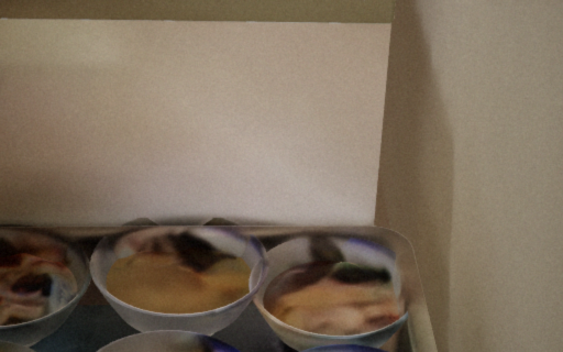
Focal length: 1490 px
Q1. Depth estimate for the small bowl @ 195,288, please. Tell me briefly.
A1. Roughly 43.3 inches from the viewpoint.

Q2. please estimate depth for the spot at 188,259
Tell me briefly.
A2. It's 44.4 inches away.

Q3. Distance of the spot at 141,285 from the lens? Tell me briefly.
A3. Somewhere near 43.3 inches.

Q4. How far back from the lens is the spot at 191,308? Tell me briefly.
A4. Depth: 42.5 inches.

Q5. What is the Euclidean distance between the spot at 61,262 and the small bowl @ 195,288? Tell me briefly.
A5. Somewhere around 4.4 inches.

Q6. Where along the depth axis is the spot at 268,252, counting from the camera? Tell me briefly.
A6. 44.2 inches.

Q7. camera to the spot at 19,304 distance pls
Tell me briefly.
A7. The spot at 19,304 sits about 42.6 inches away.

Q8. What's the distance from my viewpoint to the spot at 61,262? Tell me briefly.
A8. Roughly 44.6 inches.

